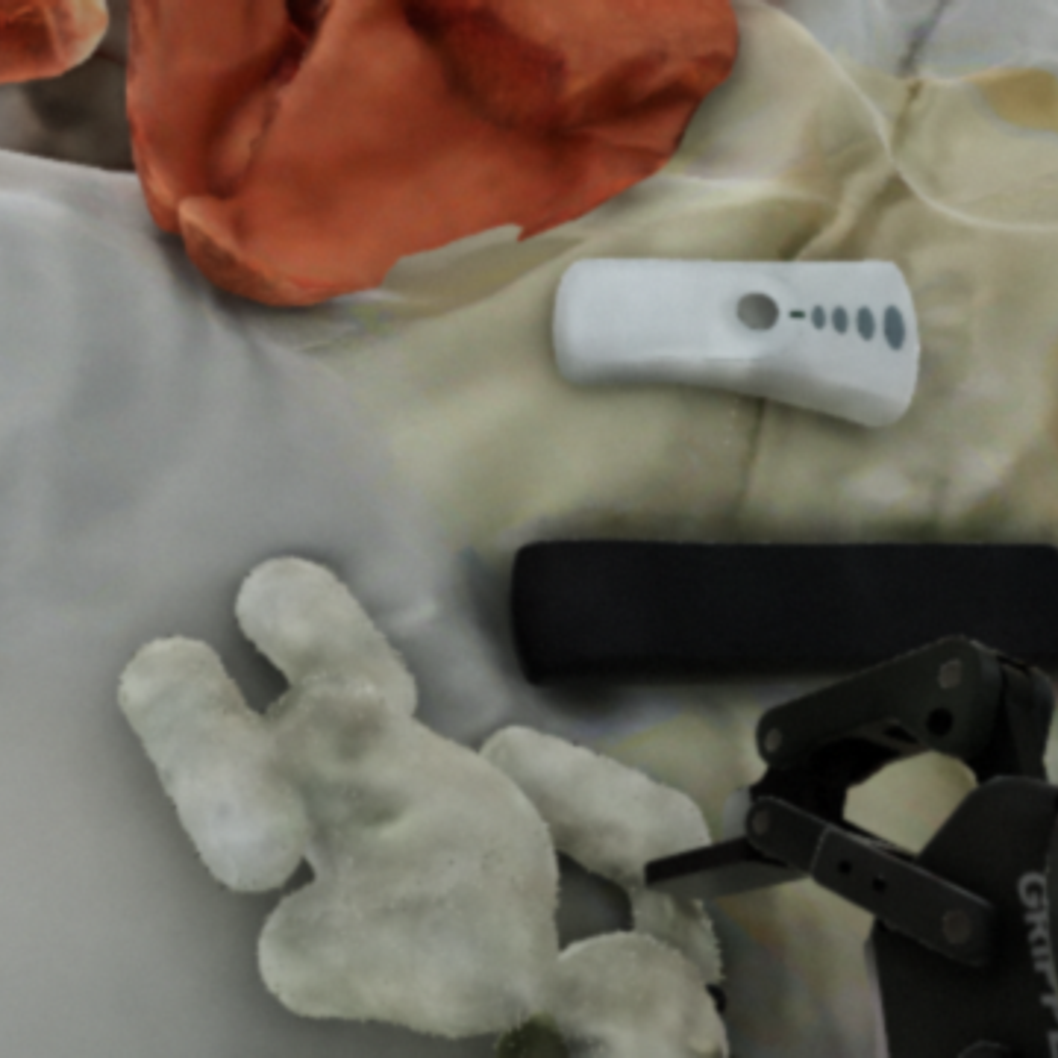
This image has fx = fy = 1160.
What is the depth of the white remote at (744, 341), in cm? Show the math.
Real span ≈ 13.2 cm
Edge pixels: (552, 339), (916, 344)
Span in pixels = √((916 - 552)² + (344 - 339)²) = 364 px
Depth = focal length × real span / span in pixels = 1160 × 13.2 / 364 = 42.1 cm
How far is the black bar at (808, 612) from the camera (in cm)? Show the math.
Real span ≈ 4.9 cm
Edge pixels: (808, 544), (808, 684)
Span in pixels = 684 - 544 = 140 px
Depth = focal length × real span / span in pixels = 1160 × 4.9 / 140 = 40.6 cm
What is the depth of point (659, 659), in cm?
37.6
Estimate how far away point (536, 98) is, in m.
0.464
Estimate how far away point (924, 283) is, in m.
0.475
